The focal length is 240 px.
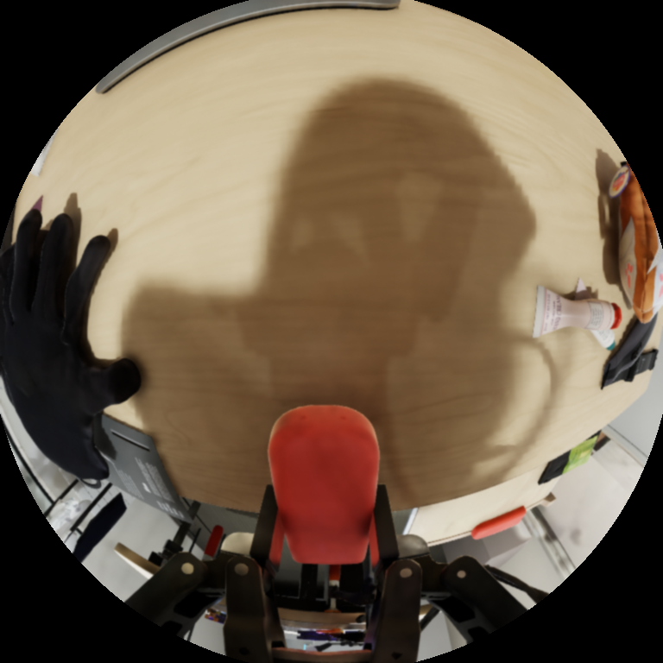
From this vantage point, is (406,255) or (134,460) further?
(134,460)

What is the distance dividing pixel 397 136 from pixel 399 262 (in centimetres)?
5.8

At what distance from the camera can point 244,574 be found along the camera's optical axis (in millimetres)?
41

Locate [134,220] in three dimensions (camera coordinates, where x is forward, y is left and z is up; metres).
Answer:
(0.084, 0.105, 0.059)

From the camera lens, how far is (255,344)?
0.100 meters

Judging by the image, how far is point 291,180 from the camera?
0.268 feet

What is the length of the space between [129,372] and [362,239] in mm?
140

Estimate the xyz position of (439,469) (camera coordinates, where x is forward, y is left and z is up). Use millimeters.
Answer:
(120, -68, -87)

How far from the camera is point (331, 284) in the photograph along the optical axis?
9.3 centimetres

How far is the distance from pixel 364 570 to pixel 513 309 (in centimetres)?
52.6

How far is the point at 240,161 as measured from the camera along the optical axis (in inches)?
3.10

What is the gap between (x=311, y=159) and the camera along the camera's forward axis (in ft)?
0.260

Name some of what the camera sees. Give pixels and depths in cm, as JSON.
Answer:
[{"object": "black glove", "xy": [77, 398], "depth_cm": 9.1}, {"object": "red case", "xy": [315, 515], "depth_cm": 7.1}]

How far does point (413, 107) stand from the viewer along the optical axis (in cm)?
6.9

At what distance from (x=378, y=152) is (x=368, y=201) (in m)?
0.025

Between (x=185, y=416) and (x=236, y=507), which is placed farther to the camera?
(x=236, y=507)

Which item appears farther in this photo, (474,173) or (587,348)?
(587,348)

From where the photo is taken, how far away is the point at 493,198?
0.080 metres
